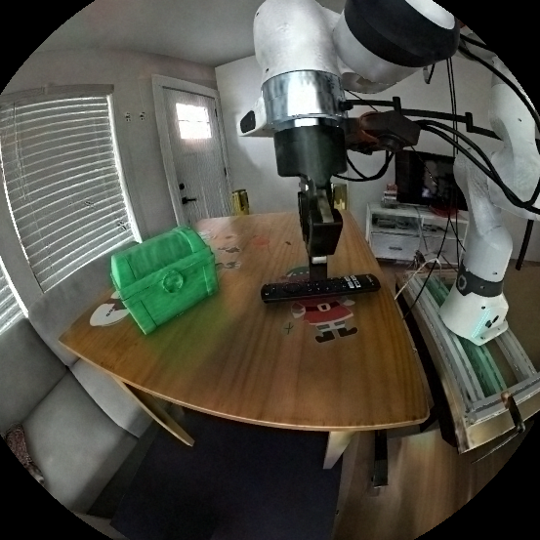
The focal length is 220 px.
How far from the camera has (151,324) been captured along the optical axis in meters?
0.243

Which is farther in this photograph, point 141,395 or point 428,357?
point 428,357

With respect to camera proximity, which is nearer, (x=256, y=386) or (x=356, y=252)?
(x=256, y=386)

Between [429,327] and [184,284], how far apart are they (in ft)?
1.809

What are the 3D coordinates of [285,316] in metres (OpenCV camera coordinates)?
(0.019, 0.055, 0.251)

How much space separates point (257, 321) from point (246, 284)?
8.6cm

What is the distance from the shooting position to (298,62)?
12.7 cm

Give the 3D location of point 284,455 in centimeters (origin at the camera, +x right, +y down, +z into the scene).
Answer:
(4.7, 53.9, 46.5)

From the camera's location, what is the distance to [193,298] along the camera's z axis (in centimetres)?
28.5

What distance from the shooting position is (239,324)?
0.812 ft

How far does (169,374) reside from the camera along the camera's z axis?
187 millimetres

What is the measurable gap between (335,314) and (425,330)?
0.383 m

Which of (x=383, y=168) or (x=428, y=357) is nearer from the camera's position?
(x=383, y=168)

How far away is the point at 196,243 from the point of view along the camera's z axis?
269mm

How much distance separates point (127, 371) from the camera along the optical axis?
18.7cm

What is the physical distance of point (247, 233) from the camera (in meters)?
0.524

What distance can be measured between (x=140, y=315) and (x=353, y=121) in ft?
1.033
